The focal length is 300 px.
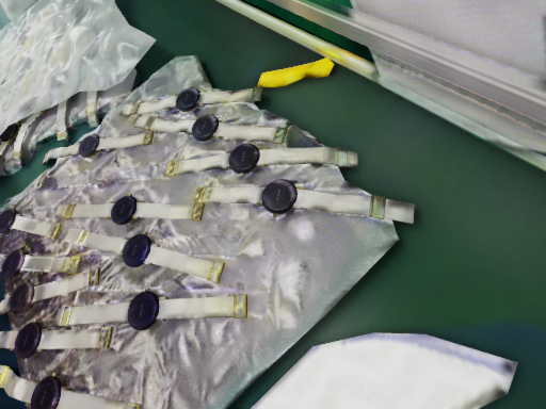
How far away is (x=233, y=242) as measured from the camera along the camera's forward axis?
0.292 m

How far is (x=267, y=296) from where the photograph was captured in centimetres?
26.0

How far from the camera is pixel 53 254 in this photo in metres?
0.367

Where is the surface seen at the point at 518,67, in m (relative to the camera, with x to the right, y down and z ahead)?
(0.159, -0.089, 0.197)

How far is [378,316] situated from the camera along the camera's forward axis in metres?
0.241

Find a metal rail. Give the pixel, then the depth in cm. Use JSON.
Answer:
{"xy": [493, 76], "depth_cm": 21.0}

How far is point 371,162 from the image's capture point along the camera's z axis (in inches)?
11.57

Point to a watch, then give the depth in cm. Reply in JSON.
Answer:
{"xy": [275, 198], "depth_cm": 28.4}

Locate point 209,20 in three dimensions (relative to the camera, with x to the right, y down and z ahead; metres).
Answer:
(-0.100, -0.290, 0.478)

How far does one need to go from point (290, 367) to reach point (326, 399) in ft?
0.118

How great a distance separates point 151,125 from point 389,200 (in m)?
0.310

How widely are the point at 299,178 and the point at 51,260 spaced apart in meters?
0.310

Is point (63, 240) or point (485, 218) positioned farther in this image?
point (63, 240)

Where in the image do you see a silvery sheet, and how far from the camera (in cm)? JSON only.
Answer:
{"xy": [173, 370], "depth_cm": 26.3}

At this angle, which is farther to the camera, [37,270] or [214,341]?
[37,270]

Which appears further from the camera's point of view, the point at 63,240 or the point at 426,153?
the point at 63,240

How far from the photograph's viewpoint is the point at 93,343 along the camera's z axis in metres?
0.297

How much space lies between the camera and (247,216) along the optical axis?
0.976ft

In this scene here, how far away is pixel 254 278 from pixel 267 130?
0.518 feet

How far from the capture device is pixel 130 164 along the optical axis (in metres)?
0.384
